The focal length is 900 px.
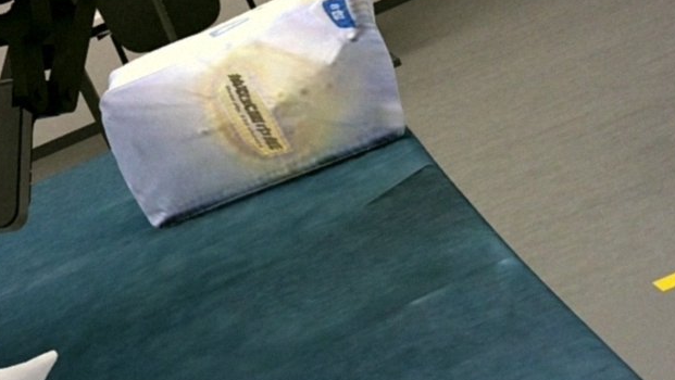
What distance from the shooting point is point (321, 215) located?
1.673ft

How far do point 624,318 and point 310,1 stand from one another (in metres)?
1.27

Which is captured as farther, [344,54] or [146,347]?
[344,54]

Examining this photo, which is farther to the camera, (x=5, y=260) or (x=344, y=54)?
(x=5, y=260)

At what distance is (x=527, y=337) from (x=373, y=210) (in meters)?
0.18

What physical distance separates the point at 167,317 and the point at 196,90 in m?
0.17

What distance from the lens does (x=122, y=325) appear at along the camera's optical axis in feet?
1.55

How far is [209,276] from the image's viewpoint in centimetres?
49.0

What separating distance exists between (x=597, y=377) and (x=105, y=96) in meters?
0.39

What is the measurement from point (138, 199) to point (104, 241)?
53mm

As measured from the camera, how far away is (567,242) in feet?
6.57

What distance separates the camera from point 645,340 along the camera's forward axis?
61.65 inches

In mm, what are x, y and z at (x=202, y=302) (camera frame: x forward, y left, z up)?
(459, 69, -57)

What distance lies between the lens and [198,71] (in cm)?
56.7

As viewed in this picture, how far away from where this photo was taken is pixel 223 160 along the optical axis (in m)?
0.59

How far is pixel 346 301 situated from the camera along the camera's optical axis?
1.300ft

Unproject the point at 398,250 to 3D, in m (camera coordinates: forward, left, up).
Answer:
(0.425, -0.029, -0.028)

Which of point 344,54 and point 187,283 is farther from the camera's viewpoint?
point 344,54

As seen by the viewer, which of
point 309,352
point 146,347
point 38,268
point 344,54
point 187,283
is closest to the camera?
point 309,352

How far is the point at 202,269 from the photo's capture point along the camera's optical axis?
0.50m

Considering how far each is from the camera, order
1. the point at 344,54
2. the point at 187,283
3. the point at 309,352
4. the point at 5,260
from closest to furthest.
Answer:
the point at 309,352
the point at 187,283
the point at 344,54
the point at 5,260

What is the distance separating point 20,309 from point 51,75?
1.002ft

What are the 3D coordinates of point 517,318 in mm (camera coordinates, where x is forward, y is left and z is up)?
(328, -66, -47)
